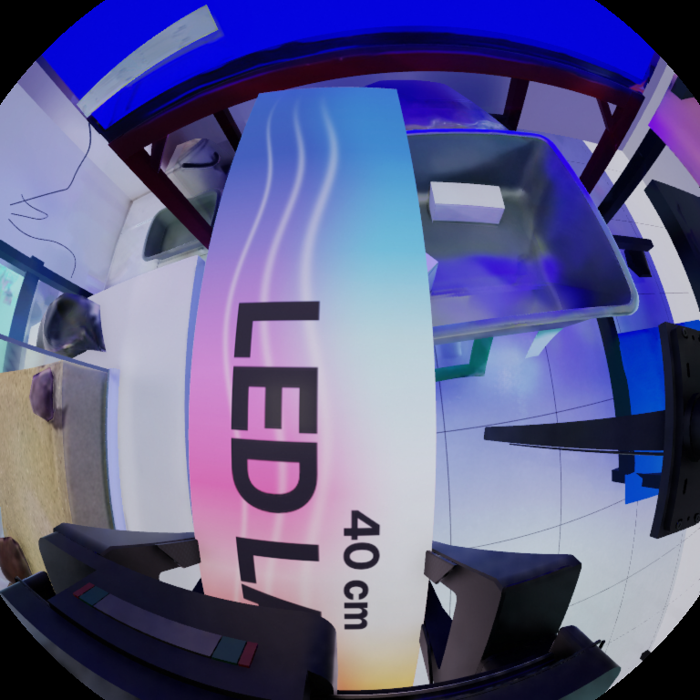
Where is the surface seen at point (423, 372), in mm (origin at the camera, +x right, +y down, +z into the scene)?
(21, 7, 84)

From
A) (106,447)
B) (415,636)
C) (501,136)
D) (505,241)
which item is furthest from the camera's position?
(505,241)

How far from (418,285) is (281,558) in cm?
9.5

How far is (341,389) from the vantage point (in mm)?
83

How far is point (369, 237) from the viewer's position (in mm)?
93

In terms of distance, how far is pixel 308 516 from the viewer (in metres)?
0.07

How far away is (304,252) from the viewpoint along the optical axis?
9.1cm

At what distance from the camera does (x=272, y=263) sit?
0.09 m

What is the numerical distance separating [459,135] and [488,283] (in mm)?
280

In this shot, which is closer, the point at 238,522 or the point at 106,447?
the point at 238,522

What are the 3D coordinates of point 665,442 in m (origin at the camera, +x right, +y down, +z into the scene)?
(0.297, 0.087, 0.151)

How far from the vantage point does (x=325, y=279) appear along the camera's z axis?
89 mm

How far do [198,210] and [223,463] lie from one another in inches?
62.76

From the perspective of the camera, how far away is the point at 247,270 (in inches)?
3.54

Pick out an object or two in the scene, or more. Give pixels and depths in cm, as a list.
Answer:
- green plastic stool [478, 355]: 79.1 cm
- small white box [452, 208]: 49.4 cm

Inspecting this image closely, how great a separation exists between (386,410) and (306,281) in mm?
46

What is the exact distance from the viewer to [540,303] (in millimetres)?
470

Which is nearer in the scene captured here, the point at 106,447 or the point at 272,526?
the point at 272,526
